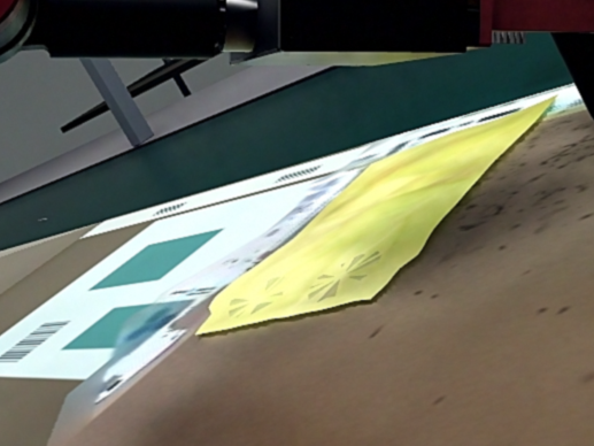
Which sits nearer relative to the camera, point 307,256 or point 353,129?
point 307,256

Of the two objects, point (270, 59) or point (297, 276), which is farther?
point (297, 276)

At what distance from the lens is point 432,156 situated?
650 mm

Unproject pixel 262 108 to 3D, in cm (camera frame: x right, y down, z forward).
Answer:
(-5.4, -18.0, 145.4)

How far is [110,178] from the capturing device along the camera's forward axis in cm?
169.6

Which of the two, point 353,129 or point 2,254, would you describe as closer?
point 353,129

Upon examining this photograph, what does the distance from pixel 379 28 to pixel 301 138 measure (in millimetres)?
624

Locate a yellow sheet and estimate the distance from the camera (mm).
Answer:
(390, 198), 613 mm

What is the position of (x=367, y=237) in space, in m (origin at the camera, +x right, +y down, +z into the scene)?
(0.042, 0.009, 0.564)

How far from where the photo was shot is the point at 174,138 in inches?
68.81

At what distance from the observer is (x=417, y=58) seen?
1.537ft

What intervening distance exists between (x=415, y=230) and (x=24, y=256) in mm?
903

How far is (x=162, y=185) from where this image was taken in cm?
127.1

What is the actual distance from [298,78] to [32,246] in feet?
1.65

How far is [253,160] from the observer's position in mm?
1072

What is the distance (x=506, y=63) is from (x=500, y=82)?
2.33 inches

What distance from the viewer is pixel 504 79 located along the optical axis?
784 mm

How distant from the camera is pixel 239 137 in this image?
1301 mm
